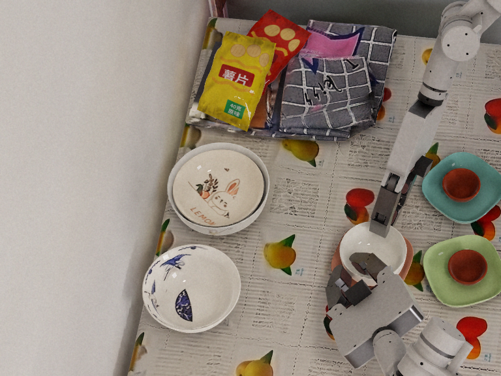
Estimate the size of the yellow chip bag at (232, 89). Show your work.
Physical size ≈ 18.2 cm
Edge pixels: (222, 120), (251, 37)
Size in the image = √((251 - 222)² + (120 - 37)²) = 88 px
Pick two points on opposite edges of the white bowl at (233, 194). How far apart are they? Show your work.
Physical size ≈ 17.9 cm
Edge pixels: (172, 188), (263, 188)
Size in the image = 263 - 172 = 91 px
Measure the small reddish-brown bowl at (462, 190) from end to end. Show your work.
Physical size ≈ 7.5 cm
Edge pixels: (448, 171), (474, 197)
Size in the image = √((474 - 448)² + (197 - 171)²) = 37 px
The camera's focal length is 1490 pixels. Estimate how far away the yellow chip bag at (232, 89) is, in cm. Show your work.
Depth = focal length × physical size / size in the image = 1490 × 18.2 / 88 = 308.2 cm
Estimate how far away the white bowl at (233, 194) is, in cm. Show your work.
Depth = focal length × physical size / size in the image = 1490 × 17.9 / 91 = 293.1 cm
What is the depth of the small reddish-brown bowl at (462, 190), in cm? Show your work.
Depth = focal length × physical size / size in the image = 1490 × 7.5 / 37 = 302.0 cm
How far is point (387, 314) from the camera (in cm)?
255.3
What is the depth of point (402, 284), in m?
2.60
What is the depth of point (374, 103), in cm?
300.3
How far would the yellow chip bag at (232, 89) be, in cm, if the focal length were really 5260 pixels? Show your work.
Depth = focal length × physical size / size in the image = 5260 × 18.2 / 88 = 1087.9 cm
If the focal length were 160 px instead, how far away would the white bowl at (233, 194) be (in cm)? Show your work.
Depth = focal length × physical size / size in the image = 160 × 17.9 / 91 = 31.5 cm
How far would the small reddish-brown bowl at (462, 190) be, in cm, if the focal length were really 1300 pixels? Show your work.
Depth = focal length × physical size / size in the image = 1300 × 7.5 / 37 = 263.5 cm
